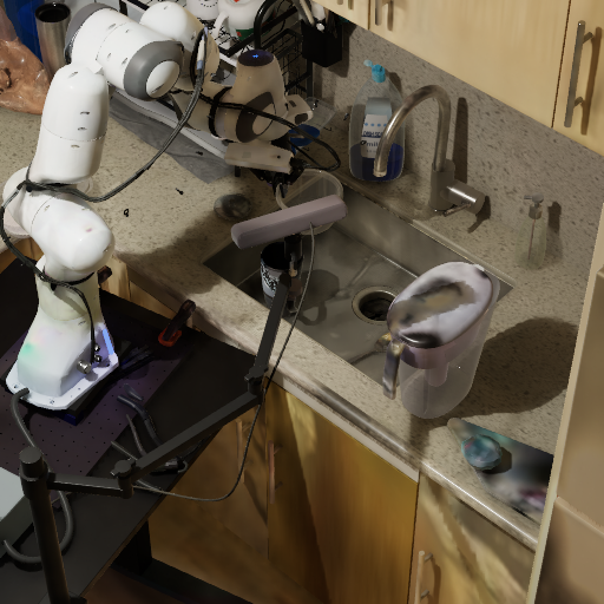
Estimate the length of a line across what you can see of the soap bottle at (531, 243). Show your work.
True span ≈ 6.1 cm
Opposite edges: (515, 243), (546, 243)
Apparent span = 546 − 515 = 31 px
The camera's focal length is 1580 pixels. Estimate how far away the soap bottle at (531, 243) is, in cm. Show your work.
Distance from the camera = focal length × true span ÷ apparent span = 1580 × 6.1 ÷ 31 = 310.9 cm
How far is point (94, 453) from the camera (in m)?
2.889
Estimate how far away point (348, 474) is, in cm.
314.5
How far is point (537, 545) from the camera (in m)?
2.638
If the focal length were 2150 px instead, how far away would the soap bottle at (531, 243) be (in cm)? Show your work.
Distance from the camera = focal length × true span ÷ apparent span = 2150 × 6.1 ÷ 31 = 423.1 cm
